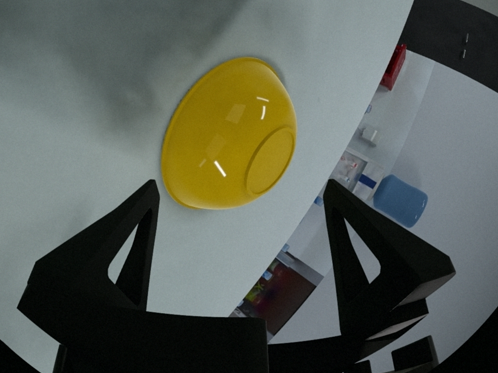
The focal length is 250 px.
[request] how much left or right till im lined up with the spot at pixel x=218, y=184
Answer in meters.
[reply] 0.015 m left to line up with the spot at pixel x=218, y=184.
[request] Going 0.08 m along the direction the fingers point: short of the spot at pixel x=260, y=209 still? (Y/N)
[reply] Y.
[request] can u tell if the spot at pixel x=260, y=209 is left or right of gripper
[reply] I'd say right.
